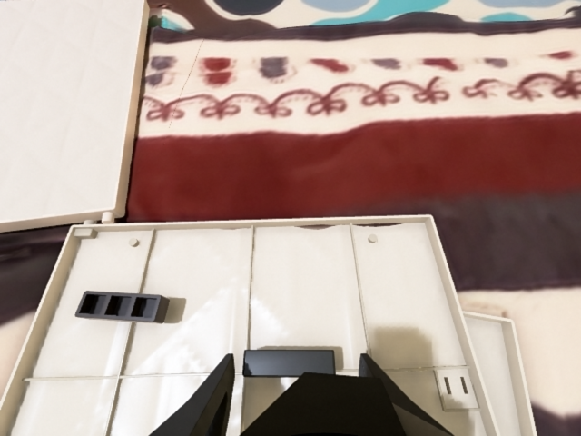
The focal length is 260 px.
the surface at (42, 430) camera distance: 0.132 m
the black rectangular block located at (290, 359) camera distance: 0.123 m
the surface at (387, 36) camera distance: 0.277 m
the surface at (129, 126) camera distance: 0.212 m
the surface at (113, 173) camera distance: 0.187 m
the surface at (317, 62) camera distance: 0.253 m
